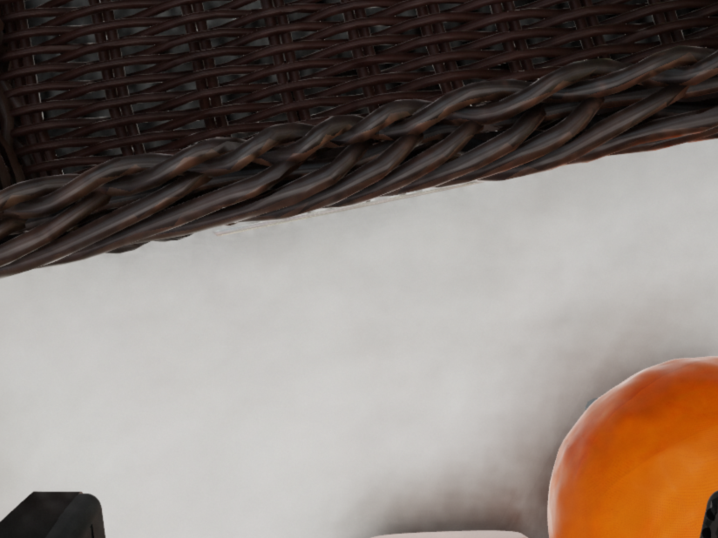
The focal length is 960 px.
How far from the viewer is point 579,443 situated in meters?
0.22

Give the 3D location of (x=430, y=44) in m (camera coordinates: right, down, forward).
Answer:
(0.019, -0.060, 0.257)

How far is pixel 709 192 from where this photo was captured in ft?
0.88

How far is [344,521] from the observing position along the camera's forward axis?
0.26 m

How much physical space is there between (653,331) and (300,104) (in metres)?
0.12

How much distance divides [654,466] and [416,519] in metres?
0.08

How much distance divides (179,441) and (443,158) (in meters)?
0.13

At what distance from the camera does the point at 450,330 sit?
26.5 cm

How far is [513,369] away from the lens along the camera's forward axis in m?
0.26

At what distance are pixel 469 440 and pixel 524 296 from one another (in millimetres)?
43

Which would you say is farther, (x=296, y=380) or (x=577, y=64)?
(x=296, y=380)

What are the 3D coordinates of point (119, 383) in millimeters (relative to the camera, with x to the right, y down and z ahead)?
(-66, 32, 265)

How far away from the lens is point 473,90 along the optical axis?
0.543 ft

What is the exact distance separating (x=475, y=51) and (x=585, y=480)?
116 millimetres

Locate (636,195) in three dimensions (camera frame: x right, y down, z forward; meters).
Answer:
(0.078, -0.021, 0.269)

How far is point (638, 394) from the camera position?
0.709 ft

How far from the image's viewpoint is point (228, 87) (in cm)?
25.7

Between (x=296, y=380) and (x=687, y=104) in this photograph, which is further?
(x=296, y=380)

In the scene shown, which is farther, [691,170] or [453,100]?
[691,170]

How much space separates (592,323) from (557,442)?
0.03m

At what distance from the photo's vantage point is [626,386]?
22.3 centimetres
